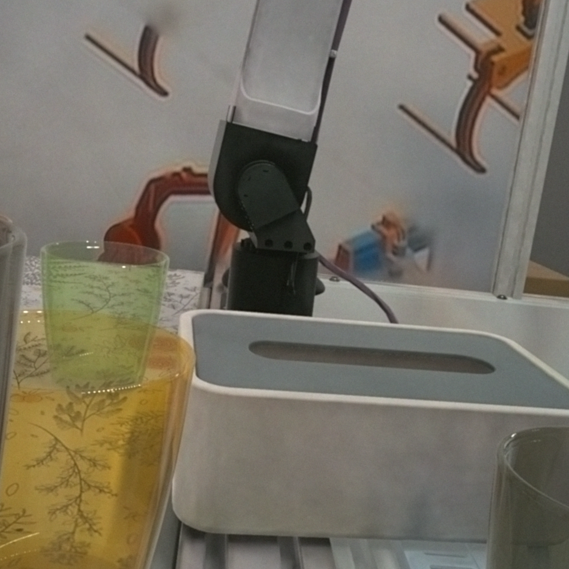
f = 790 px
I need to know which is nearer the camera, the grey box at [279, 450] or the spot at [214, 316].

the grey box at [279, 450]

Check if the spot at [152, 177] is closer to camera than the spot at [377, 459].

no

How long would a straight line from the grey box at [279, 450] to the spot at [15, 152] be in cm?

64 cm

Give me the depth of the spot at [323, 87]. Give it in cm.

55 cm

